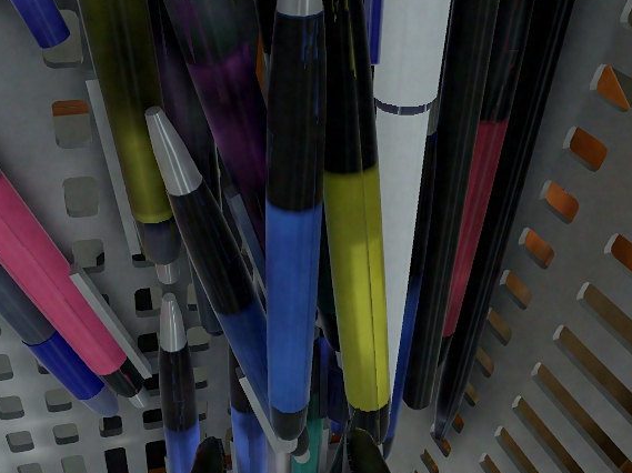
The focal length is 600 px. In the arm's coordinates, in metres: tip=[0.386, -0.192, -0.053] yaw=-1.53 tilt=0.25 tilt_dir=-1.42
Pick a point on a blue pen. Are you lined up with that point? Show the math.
Blue pen: at (179, 165)
Spot straight below the gripper: (239, 312)
Offset right in the picture ≈ -0.010 m
Offset up in the picture ≈ 0.042 m
Picture right, in the arm's axes = (cos(yaw), sin(yaw)) = (cos(-1.53), sin(-1.53)) = (0.041, -0.999)
Picture up, in the arm's axes = (-sin(yaw), cos(yaw)) = (0.999, 0.041)
Move = offset right · picture right + offset up · picture up = -0.010 · (0.041, -0.999) + 0.042 · (0.999, 0.041) = (0.042, 0.012) m
Target = tip + move = (0.386, -0.192) + (0.042, 0.012) = (0.428, -0.180) m
Distance to move = √(0.042² + 0.012²) = 0.044 m
Lined up (within 0.02 m)? 0.044 ≥ 0.02, so no
